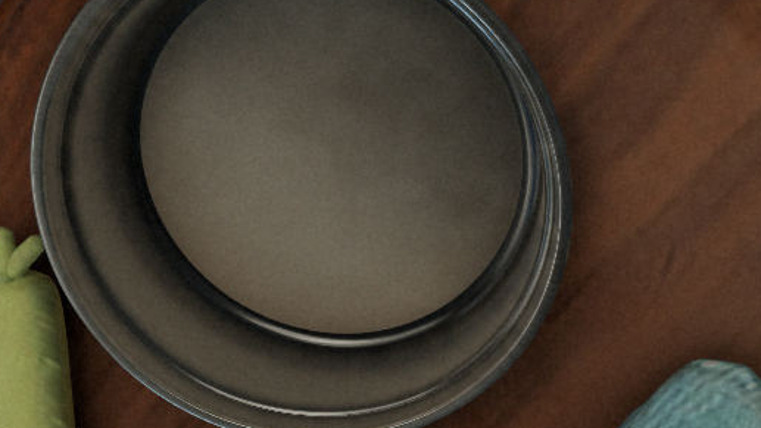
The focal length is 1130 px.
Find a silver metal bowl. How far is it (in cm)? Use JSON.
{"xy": [208, 163], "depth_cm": 23.5}
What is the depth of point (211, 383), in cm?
22.9
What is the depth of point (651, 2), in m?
0.214
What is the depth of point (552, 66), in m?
0.221
